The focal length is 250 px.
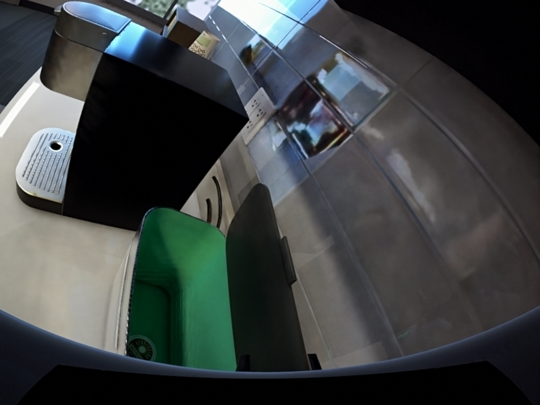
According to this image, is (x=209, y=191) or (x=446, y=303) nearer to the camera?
(x=446, y=303)

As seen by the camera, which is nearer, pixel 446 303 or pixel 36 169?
pixel 446 303

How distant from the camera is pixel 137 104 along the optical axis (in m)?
0.280

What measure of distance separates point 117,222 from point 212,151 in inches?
9.67

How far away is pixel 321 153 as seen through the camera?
426 mm

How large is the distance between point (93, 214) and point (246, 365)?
1.352 feet

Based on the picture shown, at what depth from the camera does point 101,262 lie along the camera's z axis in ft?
1.256

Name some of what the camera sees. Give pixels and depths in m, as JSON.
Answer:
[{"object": "coffee machine", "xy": [124, 147], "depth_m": 0.322}, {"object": "drip tray", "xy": [34, 203], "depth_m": 0.321}]

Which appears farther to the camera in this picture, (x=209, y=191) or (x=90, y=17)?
(x=209, y=191)

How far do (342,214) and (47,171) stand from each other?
21.32 inches

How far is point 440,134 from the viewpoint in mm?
280

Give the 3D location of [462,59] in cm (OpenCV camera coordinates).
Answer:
(24.8, -18.3, 22.3)

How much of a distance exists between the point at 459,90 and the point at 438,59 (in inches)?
2.67

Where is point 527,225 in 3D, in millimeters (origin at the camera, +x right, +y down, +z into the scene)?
(291, 26, 180)

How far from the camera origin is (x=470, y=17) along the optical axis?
0.464ft

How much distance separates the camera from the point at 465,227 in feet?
0.784

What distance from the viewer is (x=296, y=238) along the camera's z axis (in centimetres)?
42.8

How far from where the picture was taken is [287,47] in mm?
570
